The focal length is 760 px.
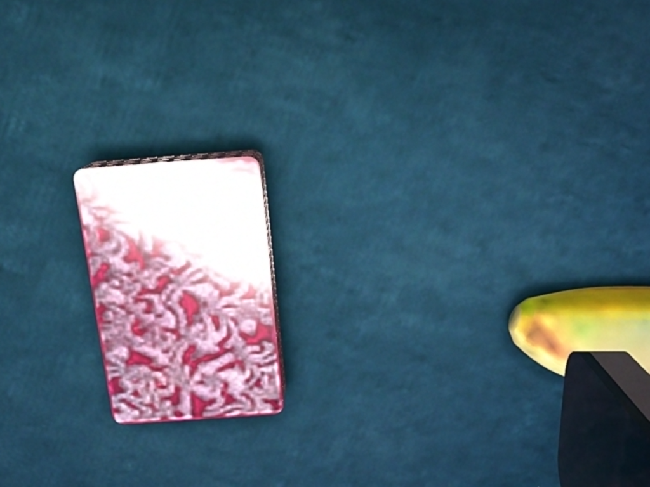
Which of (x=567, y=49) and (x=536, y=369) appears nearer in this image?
(x=567, y=49)

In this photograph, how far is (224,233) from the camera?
24.2 centimetres

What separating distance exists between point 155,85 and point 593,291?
6.32 inches

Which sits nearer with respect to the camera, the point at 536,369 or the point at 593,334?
the point at 593,334

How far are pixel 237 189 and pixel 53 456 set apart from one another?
0.128m

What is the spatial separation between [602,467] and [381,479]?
7.93 inches

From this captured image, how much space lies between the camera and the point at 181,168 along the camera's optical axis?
23.7 cm

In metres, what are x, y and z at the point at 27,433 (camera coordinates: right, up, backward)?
(-0.109, -0.070, -0.279)

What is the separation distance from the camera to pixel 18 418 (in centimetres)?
27.8

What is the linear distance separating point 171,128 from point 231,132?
0.020m

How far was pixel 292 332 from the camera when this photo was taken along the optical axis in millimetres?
268

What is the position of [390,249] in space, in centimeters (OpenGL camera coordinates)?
(2.2, -0.2, -26.0)

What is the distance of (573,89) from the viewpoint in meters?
0.245

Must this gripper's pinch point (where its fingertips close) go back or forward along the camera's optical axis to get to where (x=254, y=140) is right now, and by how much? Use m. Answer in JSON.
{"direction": "forward", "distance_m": 0.139}

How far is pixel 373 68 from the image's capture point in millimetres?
244

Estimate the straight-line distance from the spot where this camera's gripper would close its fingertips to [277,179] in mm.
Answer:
149

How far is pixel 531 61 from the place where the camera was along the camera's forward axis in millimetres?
243

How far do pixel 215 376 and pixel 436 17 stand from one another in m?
0.138

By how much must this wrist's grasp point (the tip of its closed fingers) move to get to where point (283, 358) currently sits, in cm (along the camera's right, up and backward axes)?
(-0.8, -1.8, -15.9)

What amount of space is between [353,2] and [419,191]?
0.064 m

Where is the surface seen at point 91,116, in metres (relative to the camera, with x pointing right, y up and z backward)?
(-0.076, 0.041, -0.249)

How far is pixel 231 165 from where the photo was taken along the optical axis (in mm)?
236

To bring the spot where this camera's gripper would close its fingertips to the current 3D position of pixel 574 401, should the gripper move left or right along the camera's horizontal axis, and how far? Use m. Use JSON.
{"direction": "right", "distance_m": 0.041}

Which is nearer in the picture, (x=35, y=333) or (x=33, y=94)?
(x=33, y=94)

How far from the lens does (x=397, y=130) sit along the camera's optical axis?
249 mm
